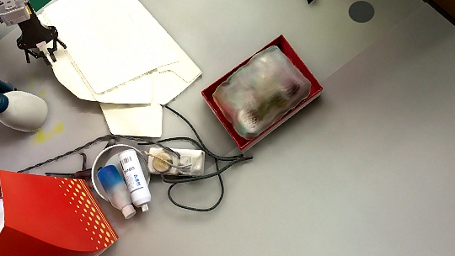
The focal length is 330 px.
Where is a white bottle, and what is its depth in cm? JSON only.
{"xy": [139, 196], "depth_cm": 66.2}
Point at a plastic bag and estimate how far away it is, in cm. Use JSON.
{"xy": [239, 101], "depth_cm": 66.0}
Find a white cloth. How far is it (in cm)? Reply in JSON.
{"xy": [117, 61], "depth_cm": 78.1}
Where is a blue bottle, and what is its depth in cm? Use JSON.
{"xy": [120, 199], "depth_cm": 66.5}
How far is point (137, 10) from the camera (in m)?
0.814
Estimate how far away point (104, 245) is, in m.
0.619
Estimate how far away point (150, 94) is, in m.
0.752
